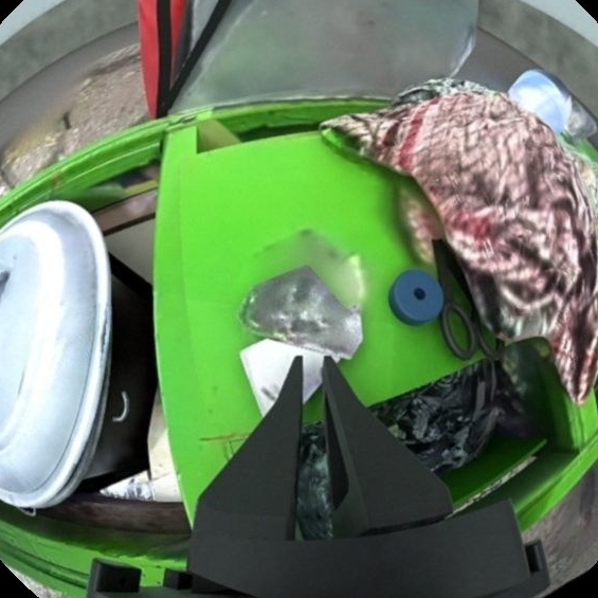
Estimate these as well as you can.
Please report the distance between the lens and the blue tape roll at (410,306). 5.5 inches
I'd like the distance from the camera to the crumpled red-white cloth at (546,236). 4.2 inches
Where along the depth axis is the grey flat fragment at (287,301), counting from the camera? 5.8 inches
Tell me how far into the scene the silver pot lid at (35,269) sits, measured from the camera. 5.1 inches
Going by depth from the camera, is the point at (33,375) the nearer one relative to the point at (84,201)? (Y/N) Y
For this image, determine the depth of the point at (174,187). 7.6 inches
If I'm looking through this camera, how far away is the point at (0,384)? 3.8 inches
